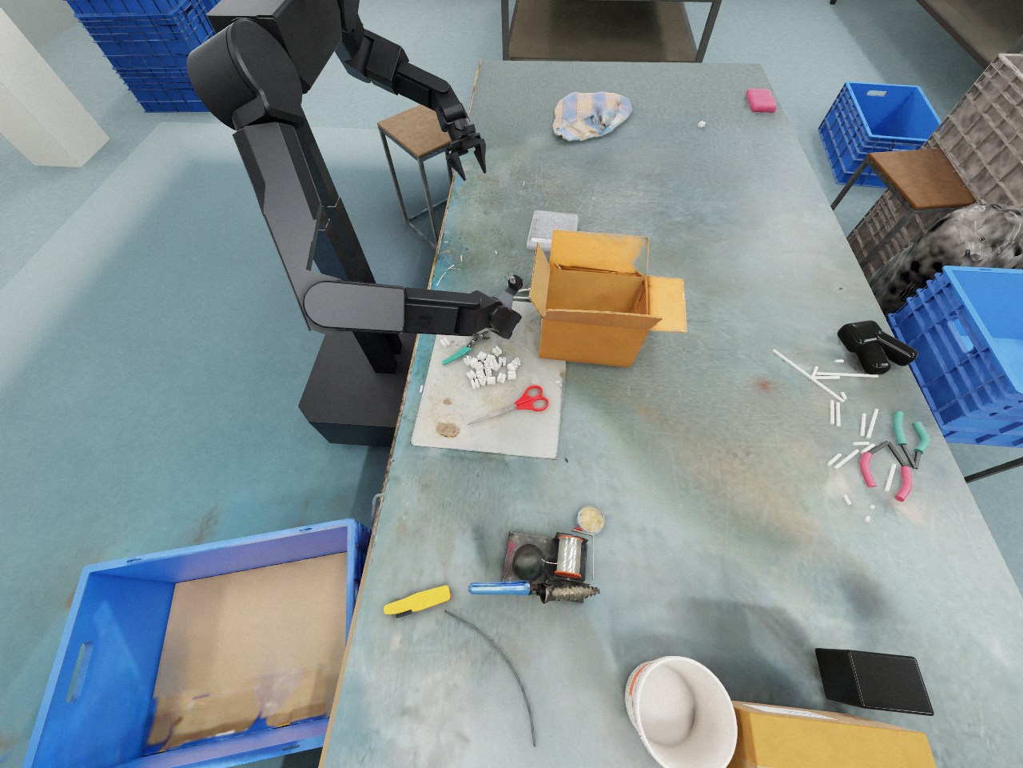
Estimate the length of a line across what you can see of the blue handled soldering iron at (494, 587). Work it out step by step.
Physical span ≈ 11.9 cm
Opposite edges: (468, 587), (539, 587)
Span in pixels = 539 − 468 = 71 px
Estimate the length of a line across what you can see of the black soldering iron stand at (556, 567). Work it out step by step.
Physical span ≈ 15.7 cm
Opposite edges: (503, 567), (585, 567)
Span in pixels = 585 − 503 = 82 px
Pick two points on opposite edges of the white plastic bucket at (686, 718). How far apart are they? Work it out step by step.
Physical span ≈ 15.6 cm
Opposite edges: (627, 712), (734, 712)
Span in pixels = 734 − 627 = 107 px
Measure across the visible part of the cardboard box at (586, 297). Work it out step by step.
Physical span ≈ 36.1 cm
Opposite edges: (529, 292), (685, 306)
Span in pixels = √((685 − 529)² + (306 − 292)²) = 157 px
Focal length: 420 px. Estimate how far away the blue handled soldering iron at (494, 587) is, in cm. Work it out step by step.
Depth = focal length × physical span / span in pixels = 420 × 11.9 / 71 = 70.4 cm
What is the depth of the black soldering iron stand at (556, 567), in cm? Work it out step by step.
Depth = focal length × physical span / span in pixels = 420 × 15.7 / 82 = 80.4 cm
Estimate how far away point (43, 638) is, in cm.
145.1
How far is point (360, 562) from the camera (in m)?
1.053
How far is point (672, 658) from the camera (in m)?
0.627
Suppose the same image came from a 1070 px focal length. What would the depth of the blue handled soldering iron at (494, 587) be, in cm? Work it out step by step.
Depth = focal length × physical span / span in pixels = 1070 × 11.9 / 71 = 179.3 cm
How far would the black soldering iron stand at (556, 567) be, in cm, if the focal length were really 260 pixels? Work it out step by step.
Depth = focal length × physical span / span in pixels = 260 × 15.7 / 82 = 49.8 cm
